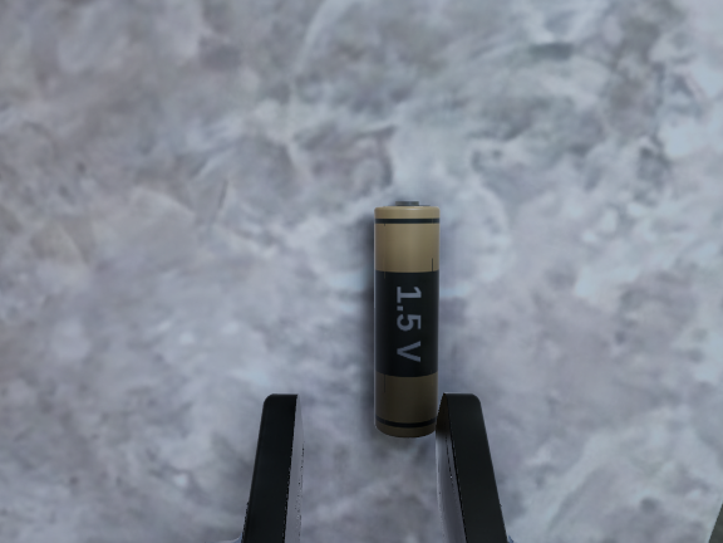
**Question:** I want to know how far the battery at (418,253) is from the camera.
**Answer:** 11.3 centimetres

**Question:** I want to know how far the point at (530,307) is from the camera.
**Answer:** 12.8 centimetres

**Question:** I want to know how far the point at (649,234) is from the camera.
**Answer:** 12.6 centimetres

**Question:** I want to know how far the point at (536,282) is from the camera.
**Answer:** 12.8 centimetres

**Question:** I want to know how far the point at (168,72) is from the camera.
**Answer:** 12.3 centimetres

